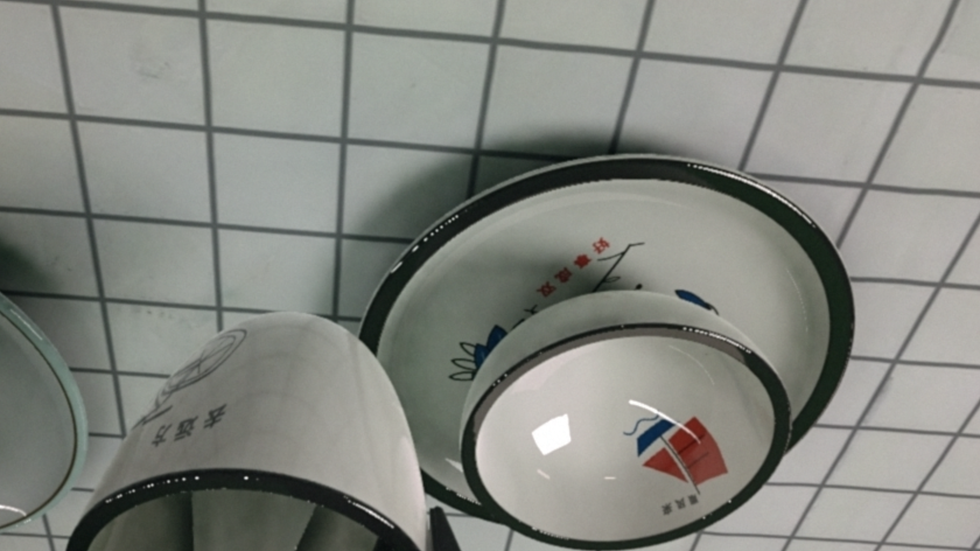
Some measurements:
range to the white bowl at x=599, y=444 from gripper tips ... 16.1 cm.
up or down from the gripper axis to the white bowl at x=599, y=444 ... Down.
